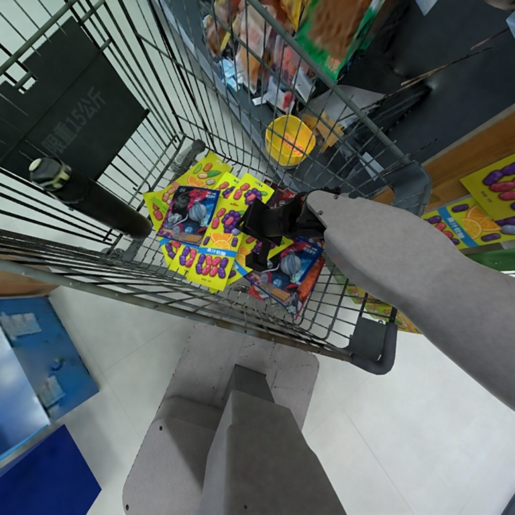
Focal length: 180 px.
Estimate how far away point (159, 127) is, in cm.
101.1
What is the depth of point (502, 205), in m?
0.307
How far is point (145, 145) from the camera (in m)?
0.984
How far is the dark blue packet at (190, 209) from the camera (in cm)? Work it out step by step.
Actual size ≈ 15.8 cm
Endpoints: (177, 241), (201, 187)
Size in the image = √((201 - 177)² + (241 - 187)²) = 59 px
Depth = focal length × actual size / size in the image = 180 × 15.8 / 59 = 48.2 cm
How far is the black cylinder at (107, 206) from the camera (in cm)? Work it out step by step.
Actual size ≈ 6.6 cm
Endpoints: (99, 222), (113, 195)
Size in the image = √((113 - 99)² + (222 - 195)²) = 30 px
Depth = focal length × actual size / size in the image = 180 × 6.6 / 30 = 39.6 cm
